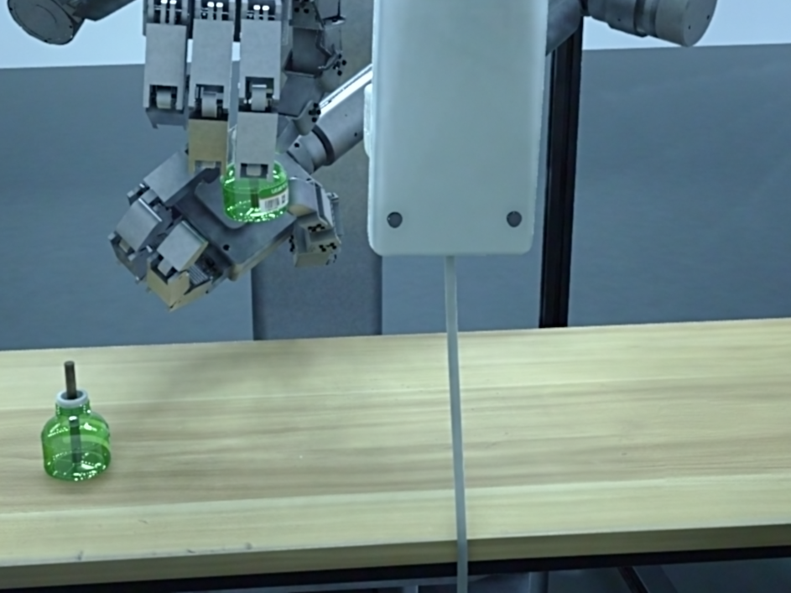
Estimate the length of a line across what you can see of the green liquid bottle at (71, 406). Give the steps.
True size ≈ 8.0 cm
Edge pixels: (66, 361), (80, 480)
Apparent size = sqrt((80 - 66)^2 + (480 - 361)^2) = 120 px
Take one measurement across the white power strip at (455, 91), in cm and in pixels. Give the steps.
True size ≈ 9.2 cm
Edge pixels: (371, 88), (542, 95)
Apparent size = sqrt((542 - 371)^2 + (95 - 88)^2) = 171 px
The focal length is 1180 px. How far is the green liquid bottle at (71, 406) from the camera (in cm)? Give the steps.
Distance from the camera = focal length * true size / apparent size = 1180 * 8.0 / 120 = 78.7 cm
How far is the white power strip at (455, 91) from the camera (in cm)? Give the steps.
Distance from the camera = focal length * true size / apparent size = 1180 * 9.2 / 171 = 63.5 cm
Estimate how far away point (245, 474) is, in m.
0.79
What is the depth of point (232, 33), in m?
0.73
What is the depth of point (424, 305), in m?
2.81
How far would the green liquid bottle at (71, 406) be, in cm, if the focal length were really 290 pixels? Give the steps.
Distance from the camera = focal length * true size / apparent size = 290 * 8.0 / 120 = 19.3 cm
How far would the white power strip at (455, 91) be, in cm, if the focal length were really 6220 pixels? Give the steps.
Distance from the camera = focal length * true size / apparent size = 6220 * 9.2 / 171 = 334.6 cm
